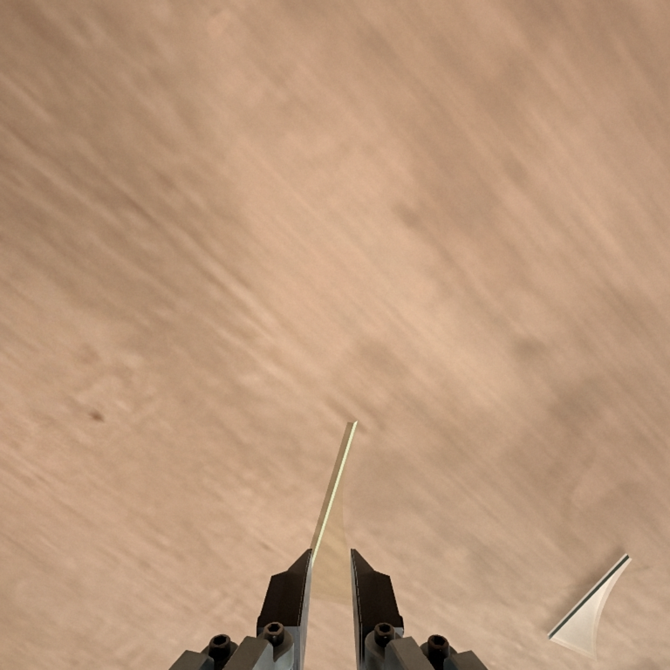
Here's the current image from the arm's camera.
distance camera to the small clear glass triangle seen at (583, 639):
24 cm.
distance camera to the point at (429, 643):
10 cm.
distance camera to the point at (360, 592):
12 cm.
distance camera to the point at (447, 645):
10 cm.
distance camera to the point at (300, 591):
12 cm.
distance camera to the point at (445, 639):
10 cm.
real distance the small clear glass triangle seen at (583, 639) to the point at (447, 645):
22 cm.
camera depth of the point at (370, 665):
10 cm.
